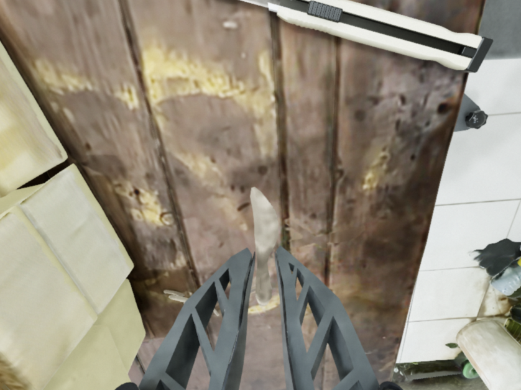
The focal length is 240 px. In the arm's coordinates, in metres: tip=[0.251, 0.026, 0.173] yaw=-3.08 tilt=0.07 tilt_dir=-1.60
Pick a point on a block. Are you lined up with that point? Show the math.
Block: pixel (6, 254)
Where the gripper would land: (266, 183)
Offset right in the picture ≈ -0.145 m
Offset up in the picture ≈ -0.009 m
Picture right, in the arm's axes = (cos(yaw), sin(yaw)) = (cos(-3.08), sin(-3.08)) = (-0.998, -0.062)
Picture up, in the arm's axes = (-sin(yaw), cos(yaw)) = (0.062, -0.998)
Move = offset right × picture right + offset up × picture up = -0.145 × (-0.998, -0.062) + (-0.009) × (0.062, -0.998) = (0.144, 0.018) m
Target = tip + move = (0.251, 0.026) + (0.144, 0.018) = (0.395, 0.044) m
Distance to move = √(0.144² + 0.018²) = 0.145 m
Lined up (within 0.02 m)? 0.145 ≥ 0.02, so no
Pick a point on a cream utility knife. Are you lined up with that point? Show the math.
Cream utility knife: pixel (388, 29)
Where the gripper would land: (266, 183)
Offset right in the picture ≈ 0.076 m
Offset up in the picture ≈ 0.109 m
Picture right, in the arm's axes = (cos(yaw), sin(yaw)) = (cos(-3.08), sin(-3.08)) = (-0.998, -0.062)
Picture up, in the arm's axes = (-sin(yaw), cos(yaw)) = (0.062, -0.998)
Move = offset right × picture right + offset up × picture up = 0.076 × (-0.998, -0.062) + 0.109 × (0.062, -0.998) = (-0.069, -0.113) m
Target = tip + move = (0.251, 0.026) + (-0.069, -0.113) = (0.182, -0.087) m
Distance to move = √((-0.069)² + (-0.113)²) = 0.132 m
Lined up (within 0.02 m)? 0.132 ≥ 0.02, so no
